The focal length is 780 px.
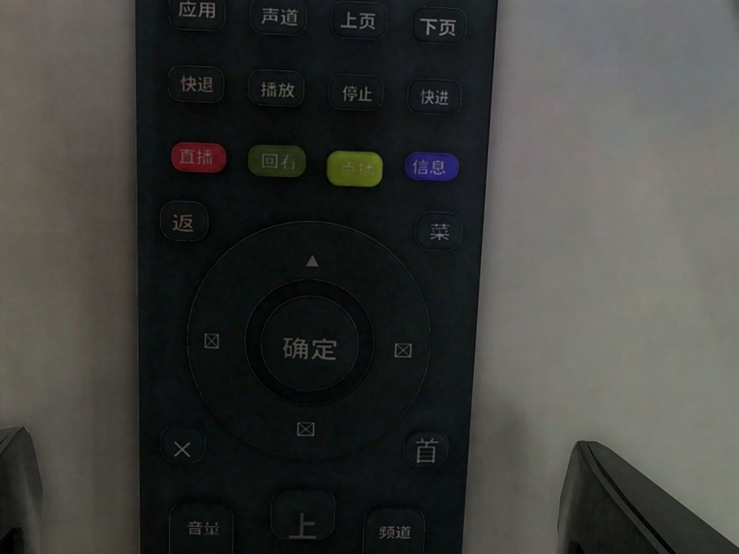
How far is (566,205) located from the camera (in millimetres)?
119

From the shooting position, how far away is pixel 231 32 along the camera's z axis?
97mm

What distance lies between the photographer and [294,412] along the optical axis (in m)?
0.104

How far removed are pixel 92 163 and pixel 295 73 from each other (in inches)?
1.47

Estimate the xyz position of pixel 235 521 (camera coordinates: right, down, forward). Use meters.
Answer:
(-0.018, 0.034, 0.108)

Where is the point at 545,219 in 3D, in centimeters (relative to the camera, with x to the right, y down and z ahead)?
(2.7, -0.9, 12.0)

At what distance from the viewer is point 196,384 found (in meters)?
0.104

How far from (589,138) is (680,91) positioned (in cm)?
1.5

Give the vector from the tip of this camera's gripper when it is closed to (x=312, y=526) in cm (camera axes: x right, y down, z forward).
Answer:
(0.1, 0.8, 0.7)

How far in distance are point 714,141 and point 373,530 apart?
7.6 cm

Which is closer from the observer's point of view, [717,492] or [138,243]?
[138,243]

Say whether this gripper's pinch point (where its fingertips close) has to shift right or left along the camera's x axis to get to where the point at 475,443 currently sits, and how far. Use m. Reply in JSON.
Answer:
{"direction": "right", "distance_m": 0.026}

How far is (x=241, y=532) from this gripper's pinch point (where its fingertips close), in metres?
0.015

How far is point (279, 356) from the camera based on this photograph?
10.3 cm

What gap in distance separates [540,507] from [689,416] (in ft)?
0.093

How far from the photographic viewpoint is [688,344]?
0.408ft

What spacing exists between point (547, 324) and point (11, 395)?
8.4cm

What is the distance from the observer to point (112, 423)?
0.402ft

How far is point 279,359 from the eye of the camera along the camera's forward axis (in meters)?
0.103

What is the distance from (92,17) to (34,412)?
0.060m

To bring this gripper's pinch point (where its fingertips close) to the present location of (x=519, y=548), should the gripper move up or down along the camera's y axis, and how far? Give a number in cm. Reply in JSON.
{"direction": "down", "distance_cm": 1.9}

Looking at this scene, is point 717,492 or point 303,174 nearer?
point 303,174

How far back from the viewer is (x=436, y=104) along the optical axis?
0.323 ft

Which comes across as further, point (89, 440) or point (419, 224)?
point (89, 440)

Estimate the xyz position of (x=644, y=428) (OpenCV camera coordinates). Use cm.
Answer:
(4.4, 2.5, 12.7)
